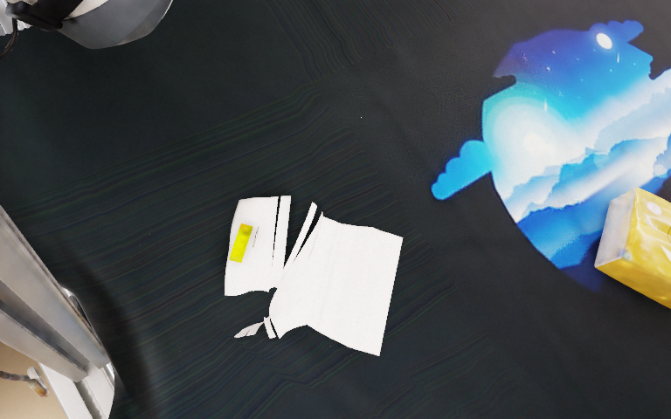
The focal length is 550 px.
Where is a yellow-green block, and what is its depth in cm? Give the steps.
Position in the image: (244, 236)
Endpoints: (235, 261), (247, 224)
Size in pixels = √((247 - 235)² + (261 - 224)²) = 39 px
True size ≈ 3.5 cm
Depth = focal length · true size / size in pixels = 550 · 3.5 / 39 = 49.4 cm
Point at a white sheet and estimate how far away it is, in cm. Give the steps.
Position in the image: (333, 283)
Endpoints: (227, 262), (393, 283)
Size in pixels = √((393 - 227)² + (283 - 262)²) = 167 px
True size ≈ 16.0 cm
Depth = focal length · true size / size in pixels = 550 · 16.0 / 167 = 52.7 cm
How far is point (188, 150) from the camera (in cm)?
53.0
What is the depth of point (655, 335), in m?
0.583
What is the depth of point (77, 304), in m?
0.452
